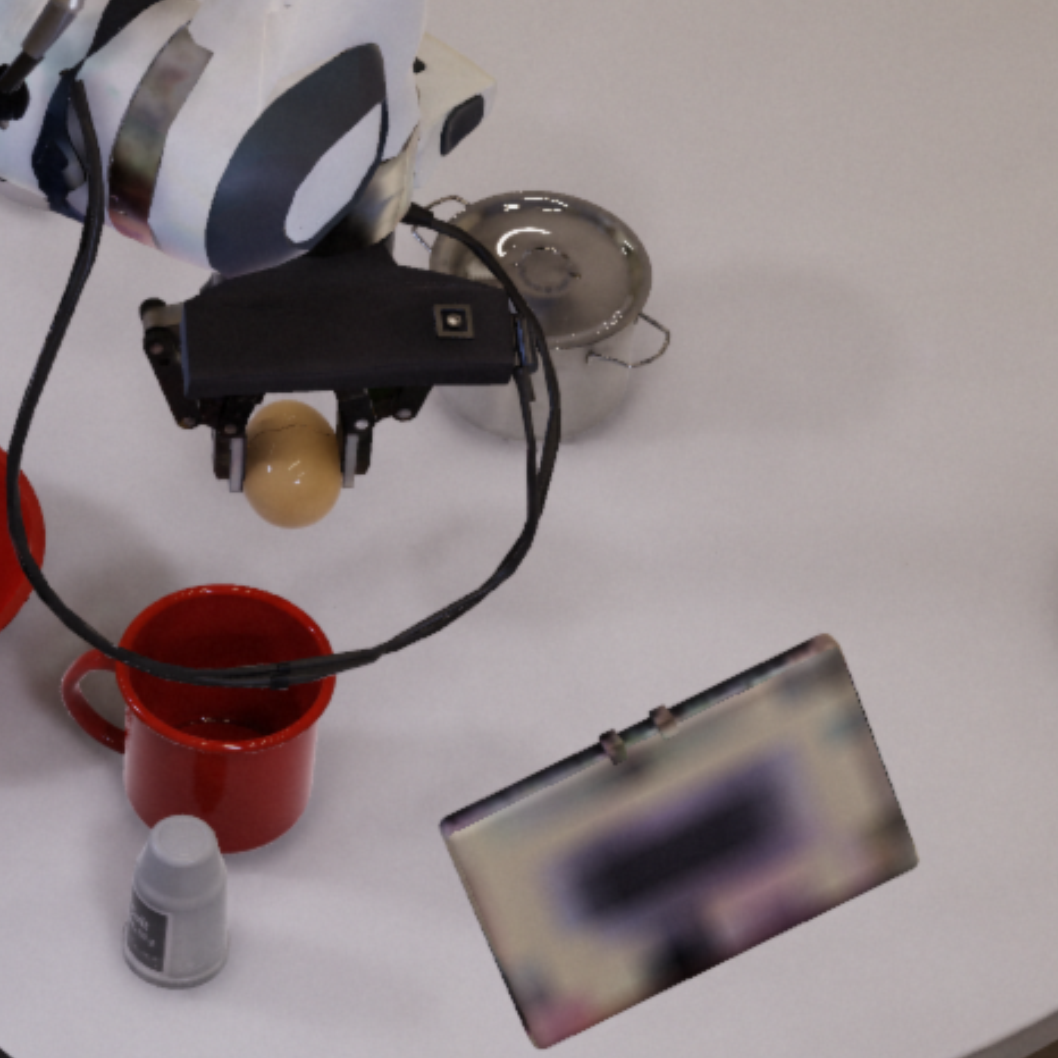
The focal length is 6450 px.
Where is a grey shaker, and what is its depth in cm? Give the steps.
Location: (196, 934)
Endpoints: (129, 902), (226, 902)
Size in pixels = 226 - 129 = 97 px
Physical size ≈ 4.0 cm
Depth = focal length * physical size / size in pixels = 6450 * 4.0 / 97 = 266.0 cm
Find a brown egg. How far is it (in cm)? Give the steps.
Location: (278, 486)
Endpoints: (292, 426), (292, 529)
Size in pixels = 529 - 426 = 103 px
Physical size ≈ 4.4 cm
Depth = focal length * physical size / size in pixels = 6450 * 4.4 / 103 = 275.5 cm
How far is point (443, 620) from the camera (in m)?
2.65
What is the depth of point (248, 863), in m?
2.73
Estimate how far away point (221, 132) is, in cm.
248.5
